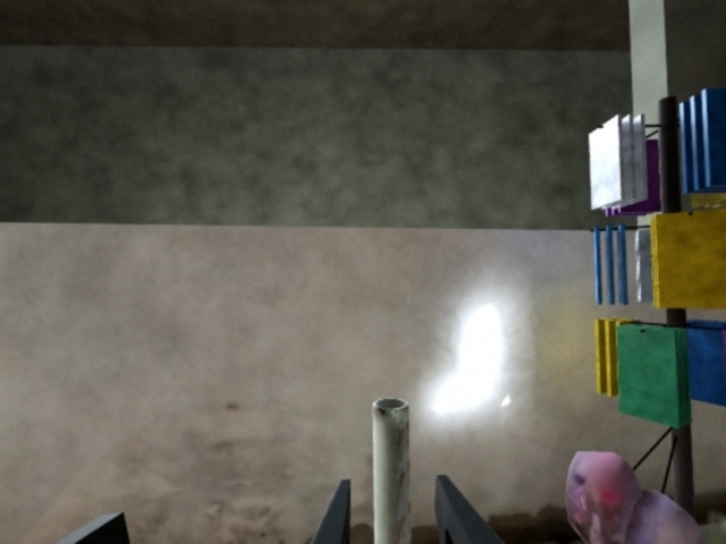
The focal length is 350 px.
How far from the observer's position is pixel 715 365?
2.180 ft

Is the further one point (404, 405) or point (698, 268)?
point (698, 268)

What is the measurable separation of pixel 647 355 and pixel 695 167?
31.6 cm

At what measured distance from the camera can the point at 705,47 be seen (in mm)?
959

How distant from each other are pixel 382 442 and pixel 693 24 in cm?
141.7

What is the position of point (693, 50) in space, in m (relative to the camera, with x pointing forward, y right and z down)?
(0.953, 0.896, -0.601)

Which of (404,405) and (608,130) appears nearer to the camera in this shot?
(404,405)

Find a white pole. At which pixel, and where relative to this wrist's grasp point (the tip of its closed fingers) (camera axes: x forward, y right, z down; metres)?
(385, 460), offset (0.022, -0.001, 0.001)

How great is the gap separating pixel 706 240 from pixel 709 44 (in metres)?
0.817

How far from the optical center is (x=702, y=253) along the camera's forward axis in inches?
21.66

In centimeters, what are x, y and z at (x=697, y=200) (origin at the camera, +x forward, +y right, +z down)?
(69.3, 65.8, -14.2)

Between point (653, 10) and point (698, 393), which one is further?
point (653, 10)

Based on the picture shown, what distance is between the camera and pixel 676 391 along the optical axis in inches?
22.01

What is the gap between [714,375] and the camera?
666 millimetres

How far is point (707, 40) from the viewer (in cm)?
96.1

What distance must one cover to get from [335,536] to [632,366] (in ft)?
2.347

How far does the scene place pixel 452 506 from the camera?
3.84 inches

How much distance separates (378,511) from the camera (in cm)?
14.3
